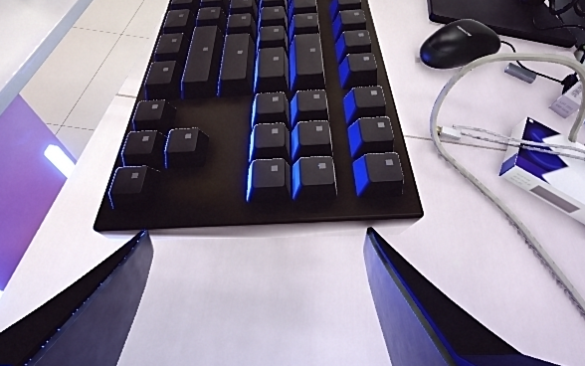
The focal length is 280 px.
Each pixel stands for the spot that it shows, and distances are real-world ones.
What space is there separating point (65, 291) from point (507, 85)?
467 millimetres

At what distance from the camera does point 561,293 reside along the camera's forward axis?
23.9 centimetres

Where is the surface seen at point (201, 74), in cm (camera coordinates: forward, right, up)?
(14.3, -4.6, 5.5)

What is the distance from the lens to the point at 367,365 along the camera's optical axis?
0.664 ft

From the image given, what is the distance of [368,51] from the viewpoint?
14.8cm

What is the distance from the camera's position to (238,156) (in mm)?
128

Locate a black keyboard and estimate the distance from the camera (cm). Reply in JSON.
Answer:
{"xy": [273, 145], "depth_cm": 11.8}

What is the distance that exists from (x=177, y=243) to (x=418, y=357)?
0.199 metres

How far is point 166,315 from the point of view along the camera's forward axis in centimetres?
20.6

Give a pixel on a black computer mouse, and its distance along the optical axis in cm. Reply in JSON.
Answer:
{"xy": [462, 46], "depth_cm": 34.1}

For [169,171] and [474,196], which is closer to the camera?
[169,171]

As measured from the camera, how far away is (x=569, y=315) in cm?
23.1

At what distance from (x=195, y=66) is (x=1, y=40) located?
37.2 centimetres

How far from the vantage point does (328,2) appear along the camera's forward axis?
0.181 meters

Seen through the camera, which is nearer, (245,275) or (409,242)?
(245,275)

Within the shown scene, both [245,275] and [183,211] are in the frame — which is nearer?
[183,211]

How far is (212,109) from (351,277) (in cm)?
16.8

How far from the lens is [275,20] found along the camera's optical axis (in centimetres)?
16.2

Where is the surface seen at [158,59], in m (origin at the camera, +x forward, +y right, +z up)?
(0.155, -0.073, 0.068)
